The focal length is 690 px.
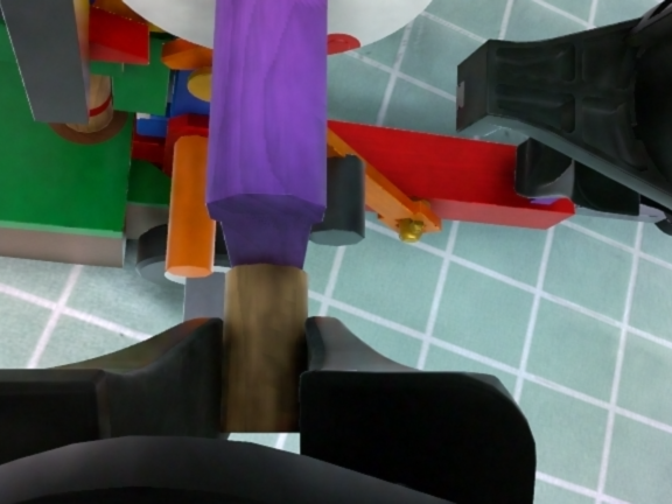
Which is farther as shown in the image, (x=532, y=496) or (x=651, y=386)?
(x=651, y=386)

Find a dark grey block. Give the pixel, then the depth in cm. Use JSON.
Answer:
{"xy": [47, 30], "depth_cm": 11.4}

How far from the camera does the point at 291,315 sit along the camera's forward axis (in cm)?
12.7

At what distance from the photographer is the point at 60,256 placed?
0.25 meters

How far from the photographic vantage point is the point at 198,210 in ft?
0.67

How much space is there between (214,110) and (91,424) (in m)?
0.05

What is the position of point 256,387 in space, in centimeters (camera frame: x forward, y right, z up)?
(12.1, -1.4, -2.4)

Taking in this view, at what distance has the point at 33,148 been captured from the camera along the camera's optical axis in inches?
8.64

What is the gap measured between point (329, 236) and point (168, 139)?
59 millimetres

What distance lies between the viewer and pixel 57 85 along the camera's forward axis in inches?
5.19

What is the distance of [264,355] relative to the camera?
12.3 cm

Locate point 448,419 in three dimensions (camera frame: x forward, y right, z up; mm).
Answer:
(68, 11, -16)

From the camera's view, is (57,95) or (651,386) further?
(651,386)

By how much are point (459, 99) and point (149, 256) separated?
112mm

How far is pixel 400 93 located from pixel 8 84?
170 millimetres

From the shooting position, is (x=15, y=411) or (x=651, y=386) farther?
(x=651, y=386)

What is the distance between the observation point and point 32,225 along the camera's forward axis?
215 mm

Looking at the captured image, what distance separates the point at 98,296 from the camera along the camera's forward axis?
259 mm
